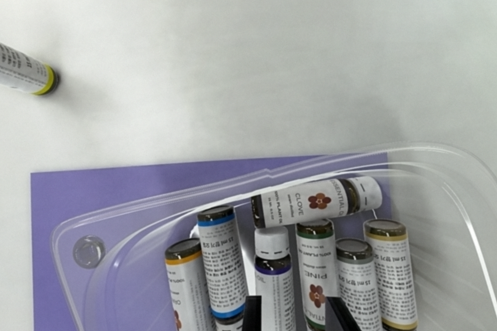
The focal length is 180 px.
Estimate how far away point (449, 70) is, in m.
0.141
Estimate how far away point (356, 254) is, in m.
0.108
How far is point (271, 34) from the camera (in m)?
0.139
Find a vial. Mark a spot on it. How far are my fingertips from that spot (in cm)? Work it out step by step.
Where the fingertips would meet: at (293, 315), depth ≈ 8.6 cm
Vial: at (225, 287), depth ≈ 10.5 cm
Forward = object depth - fingertip depth = 10.5 - 8.6 = 1.9 cm
Right of the fingertips ≈ -3.5 cm
Down from the fingertips ≈ -0.1 cm
Straight-line distance = √(forward² + right² + down²) = √(1.9² + (-3.5)² + (-0.1)²) = 4.0 cm
